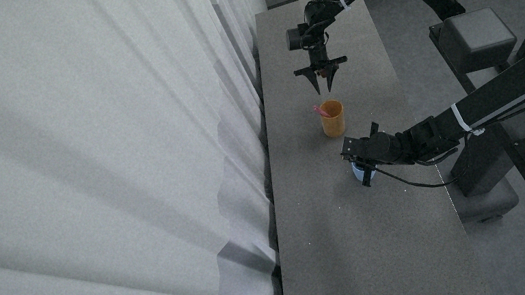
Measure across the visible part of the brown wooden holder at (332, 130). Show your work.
Physical span ≈ 14.4 cm
Edge pixels: (330, 99), (334, 137)
Span in the image = √((334 - 330)² + (137 - 99)²) = 38 px
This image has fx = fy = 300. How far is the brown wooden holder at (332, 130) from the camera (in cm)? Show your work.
Distance from the camera = focal length · physical span / span in the image = 300 · 14.4 / 38 = 113.7 cm
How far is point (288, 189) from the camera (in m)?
1.078
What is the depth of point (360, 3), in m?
1.456
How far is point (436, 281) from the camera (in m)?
0.815
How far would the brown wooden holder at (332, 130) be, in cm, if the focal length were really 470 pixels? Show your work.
Distance from the camera = focal length · physical span / span in the image = 470 · 14.4 / 38 = 178.1 cm
